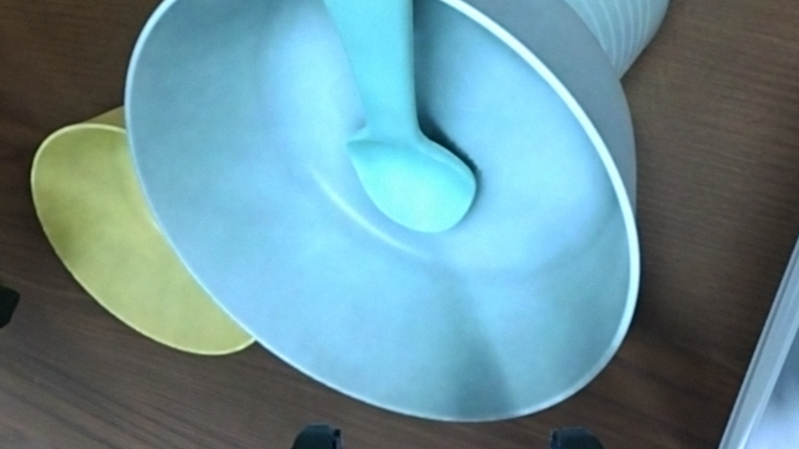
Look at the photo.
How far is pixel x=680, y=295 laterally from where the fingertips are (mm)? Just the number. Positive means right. 92
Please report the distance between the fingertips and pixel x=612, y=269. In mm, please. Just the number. 80
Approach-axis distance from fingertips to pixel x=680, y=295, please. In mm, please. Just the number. 171
